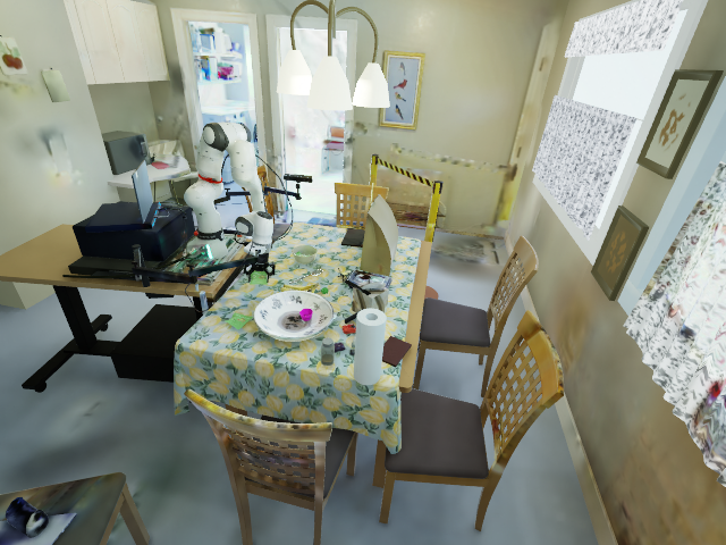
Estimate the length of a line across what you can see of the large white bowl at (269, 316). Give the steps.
Actual span ≈ 33.6 cm
Edge pixels: (254, 316), (333, 316)
Span in pixels = 333 − 254 = 79 px
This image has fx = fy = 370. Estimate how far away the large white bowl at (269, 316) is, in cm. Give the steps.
Depth = focal length × actual span / span in pixels = 370 × 33.6 / 79 = 157.4 cm
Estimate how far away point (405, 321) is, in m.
1.70
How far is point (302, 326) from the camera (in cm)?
161.3
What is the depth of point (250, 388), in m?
1.49
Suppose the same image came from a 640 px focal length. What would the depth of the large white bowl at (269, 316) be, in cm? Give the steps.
Depth = focal length × actual span / span in pixels = 640 × 33.6 / 79 = 272.2 cm
